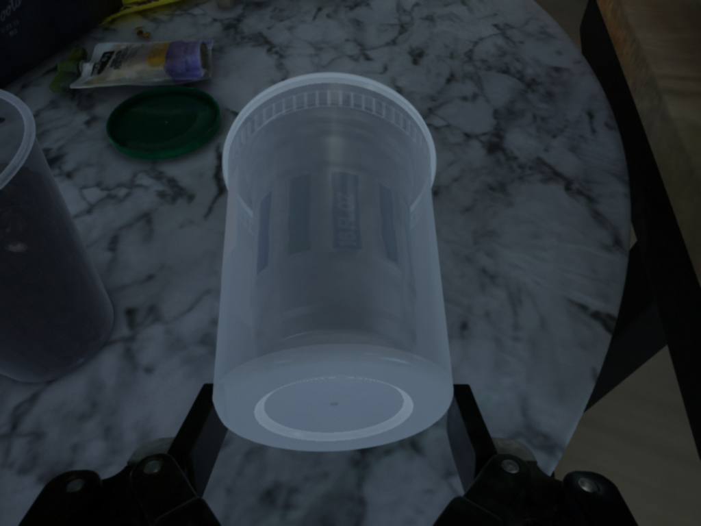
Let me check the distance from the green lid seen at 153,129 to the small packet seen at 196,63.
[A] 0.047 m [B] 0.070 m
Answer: [B] 0.070 m
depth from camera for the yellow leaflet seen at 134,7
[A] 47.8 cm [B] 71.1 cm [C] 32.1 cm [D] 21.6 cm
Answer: [A] 47.8 cm
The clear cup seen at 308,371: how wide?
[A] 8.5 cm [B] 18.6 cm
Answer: [A] 8.5 cm
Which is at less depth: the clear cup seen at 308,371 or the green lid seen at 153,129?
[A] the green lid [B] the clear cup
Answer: [B] the clear cup
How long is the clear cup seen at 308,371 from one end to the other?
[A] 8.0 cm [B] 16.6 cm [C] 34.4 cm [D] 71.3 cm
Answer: [B] 16.6 cm
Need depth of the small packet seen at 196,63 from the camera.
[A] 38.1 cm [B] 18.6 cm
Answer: [A] 38.1 cm
